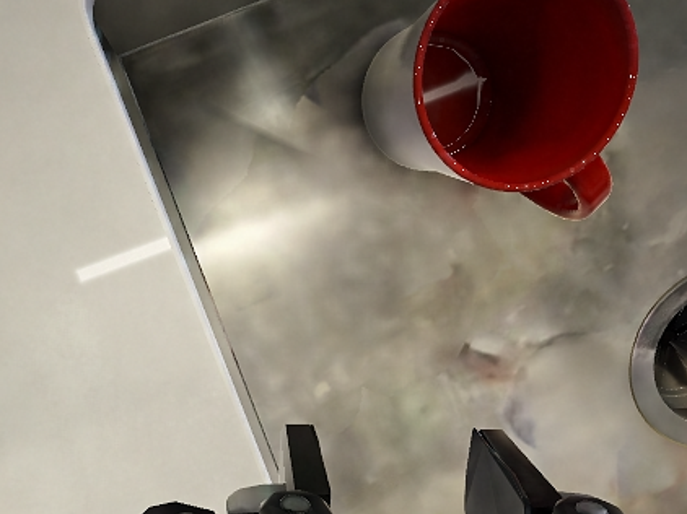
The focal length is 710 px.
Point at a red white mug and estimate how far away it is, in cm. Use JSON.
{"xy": [534, 119], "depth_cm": 33.0}
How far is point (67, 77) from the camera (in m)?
0.206
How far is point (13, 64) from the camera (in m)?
0.204
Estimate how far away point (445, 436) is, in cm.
42.5
